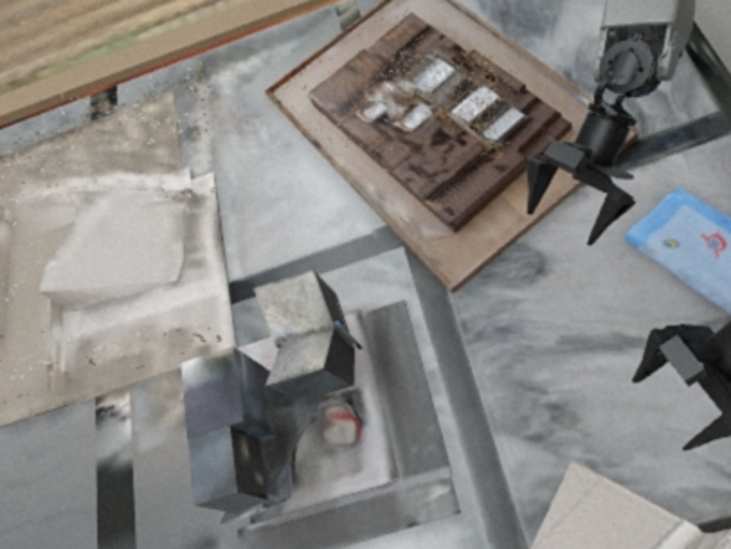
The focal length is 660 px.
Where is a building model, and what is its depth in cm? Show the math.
Location: (335, 382)
Opposite edges: (265, 284), (340, 546)
Size in pixels = √((340 − 265)² + (546 − 284)²) = 273 px
Actual size ≈ 40.5 cm
Depth = focal length × actual size / size in pixels = 660 × 40.5 / 273 = 97.9 cm
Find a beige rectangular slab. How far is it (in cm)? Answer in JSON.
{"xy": [72, 296], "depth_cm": 122.9}
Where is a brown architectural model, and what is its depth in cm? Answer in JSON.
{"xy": [474, 175], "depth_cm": 116.7}
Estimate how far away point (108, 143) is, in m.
1.464
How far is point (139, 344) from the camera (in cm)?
121.4
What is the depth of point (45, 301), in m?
1.310
